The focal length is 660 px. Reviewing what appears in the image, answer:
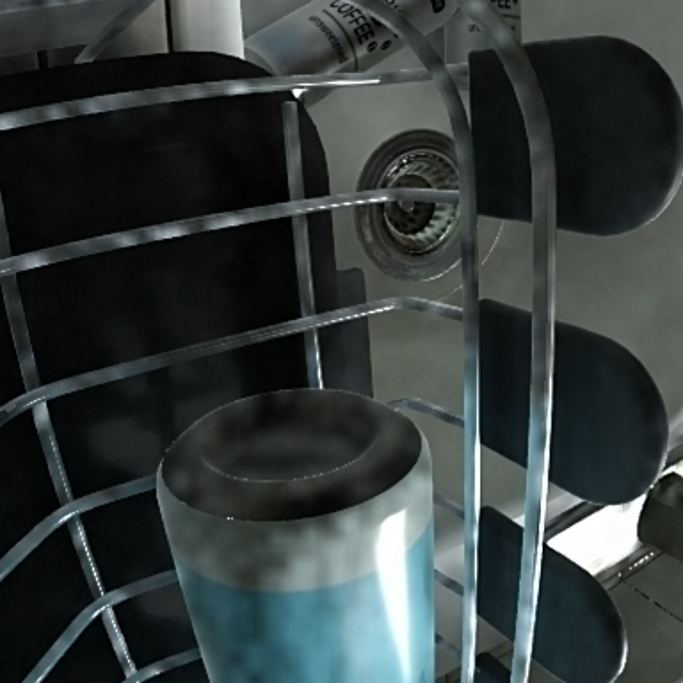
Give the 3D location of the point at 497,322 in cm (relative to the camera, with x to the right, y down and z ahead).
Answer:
(3.6, -0.5, 15.1)

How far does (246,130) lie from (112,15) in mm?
61

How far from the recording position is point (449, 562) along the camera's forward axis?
296mm

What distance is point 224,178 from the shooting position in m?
0.181

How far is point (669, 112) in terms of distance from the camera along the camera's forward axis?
0.315ft

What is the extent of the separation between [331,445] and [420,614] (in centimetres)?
4.2

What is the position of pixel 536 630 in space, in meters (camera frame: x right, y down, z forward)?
(0.053, 0.079, 0.161)

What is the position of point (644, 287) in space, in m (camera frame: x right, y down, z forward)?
(0.213, -0.040, 0.427)

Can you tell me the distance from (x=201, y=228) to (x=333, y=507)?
0.236ft

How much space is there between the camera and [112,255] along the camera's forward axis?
17.2 cm

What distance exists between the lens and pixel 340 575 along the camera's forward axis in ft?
0.378

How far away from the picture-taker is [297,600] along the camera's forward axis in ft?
0.378

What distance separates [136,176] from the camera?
0.169 m

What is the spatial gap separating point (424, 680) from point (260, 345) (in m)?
0.107

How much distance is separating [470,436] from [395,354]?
31.3 centimetres

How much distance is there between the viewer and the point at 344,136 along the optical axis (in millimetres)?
438

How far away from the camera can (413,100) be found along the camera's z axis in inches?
17.99

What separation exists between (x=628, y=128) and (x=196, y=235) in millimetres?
120
